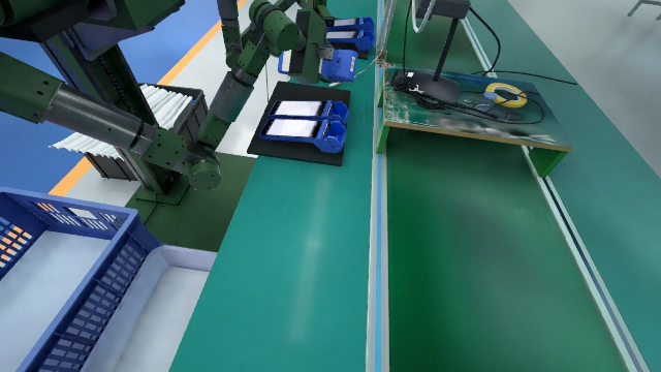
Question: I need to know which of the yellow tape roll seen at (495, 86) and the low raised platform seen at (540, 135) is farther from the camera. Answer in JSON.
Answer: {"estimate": "yellow tape roll"}

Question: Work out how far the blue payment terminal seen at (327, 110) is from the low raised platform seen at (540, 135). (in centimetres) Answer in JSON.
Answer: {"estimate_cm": 54.8}

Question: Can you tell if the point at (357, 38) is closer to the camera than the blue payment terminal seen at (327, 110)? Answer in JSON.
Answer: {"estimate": false}

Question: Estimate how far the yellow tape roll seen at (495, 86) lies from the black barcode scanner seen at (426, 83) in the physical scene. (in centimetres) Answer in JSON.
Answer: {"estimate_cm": 22.7}

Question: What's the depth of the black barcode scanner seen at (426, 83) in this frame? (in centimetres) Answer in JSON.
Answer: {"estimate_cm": 75.1}

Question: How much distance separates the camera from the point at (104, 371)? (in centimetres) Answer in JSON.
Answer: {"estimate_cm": 64.0}

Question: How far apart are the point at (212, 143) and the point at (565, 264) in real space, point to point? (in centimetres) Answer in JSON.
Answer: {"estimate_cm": 82.7}

